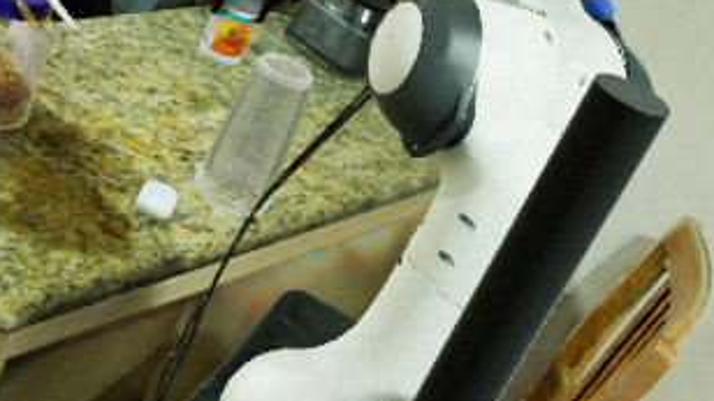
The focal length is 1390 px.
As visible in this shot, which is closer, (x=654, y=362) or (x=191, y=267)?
(x=191, y=267)

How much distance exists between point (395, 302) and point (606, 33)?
25.4 cm

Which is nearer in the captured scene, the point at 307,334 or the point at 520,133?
the point at 520,133

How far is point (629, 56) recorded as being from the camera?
3.418 ft

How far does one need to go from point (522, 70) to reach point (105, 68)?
1.041 metres

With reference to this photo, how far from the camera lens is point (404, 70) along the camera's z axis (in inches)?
38.07

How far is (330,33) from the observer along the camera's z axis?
2.226 meters

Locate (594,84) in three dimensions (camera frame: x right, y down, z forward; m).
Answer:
(0.074, -0.037, 0.451)

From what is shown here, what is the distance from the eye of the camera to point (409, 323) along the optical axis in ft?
3.244

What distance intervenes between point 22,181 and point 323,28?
0.784 meters

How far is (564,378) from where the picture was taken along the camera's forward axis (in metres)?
2.224

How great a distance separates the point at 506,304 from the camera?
0.478 metres

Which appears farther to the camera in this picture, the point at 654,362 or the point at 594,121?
the point at 654,362

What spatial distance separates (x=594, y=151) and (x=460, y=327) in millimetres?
82

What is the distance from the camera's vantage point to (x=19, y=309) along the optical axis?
1.372 meters

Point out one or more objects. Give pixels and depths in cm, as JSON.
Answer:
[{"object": "wooden chair", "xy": [671, 314], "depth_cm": 194.3}, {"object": "clear cup", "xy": [263, 100], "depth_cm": 165.3}, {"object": "supplement bottle", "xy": [237, 12], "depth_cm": 154.8}]

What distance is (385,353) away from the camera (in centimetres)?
100.2

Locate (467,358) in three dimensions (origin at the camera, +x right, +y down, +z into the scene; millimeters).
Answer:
(37, 54, 490)
